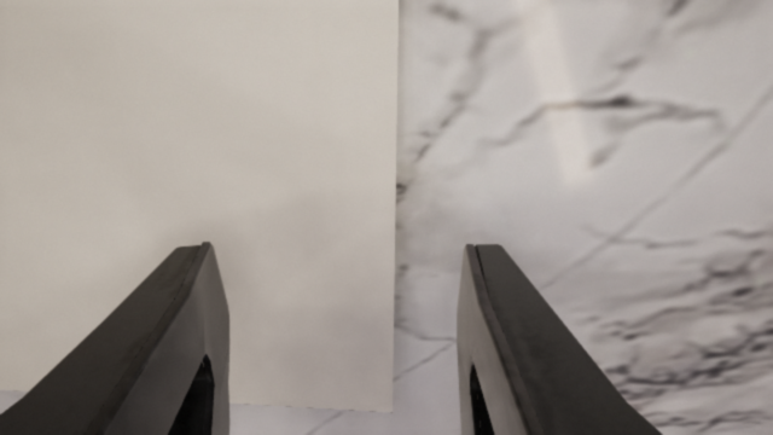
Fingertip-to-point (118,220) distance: 5 centimeters.
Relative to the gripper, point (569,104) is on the right.
